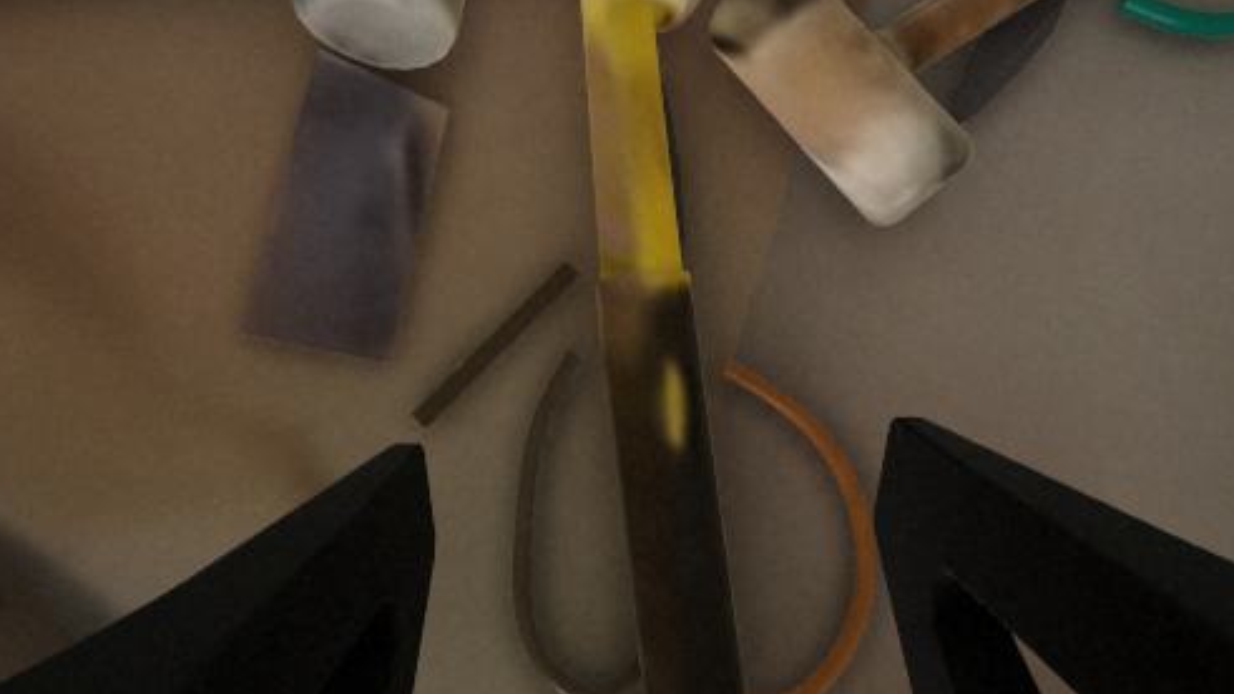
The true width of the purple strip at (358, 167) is five centimetres.
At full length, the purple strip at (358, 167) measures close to nine centimetres.
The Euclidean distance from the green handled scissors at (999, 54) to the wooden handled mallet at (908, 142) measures eight centimetres.
